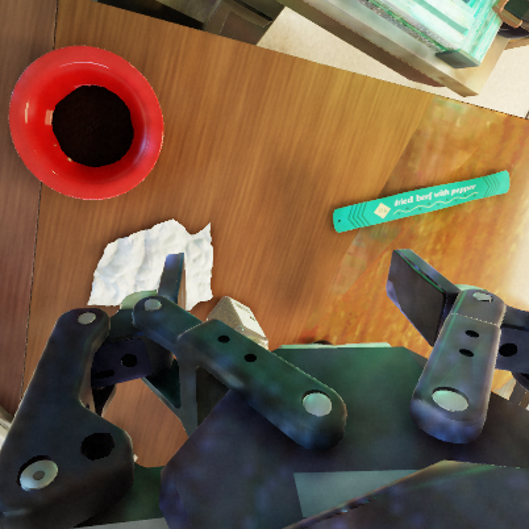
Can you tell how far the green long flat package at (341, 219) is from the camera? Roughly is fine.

The green long flat package at (341, 219) sits about 50 centimeters away.

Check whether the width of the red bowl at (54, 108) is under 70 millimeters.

Nope

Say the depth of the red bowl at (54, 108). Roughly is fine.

Depth: 40 centimeters.

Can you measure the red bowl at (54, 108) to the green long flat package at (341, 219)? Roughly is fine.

Close to 36 centimeters.

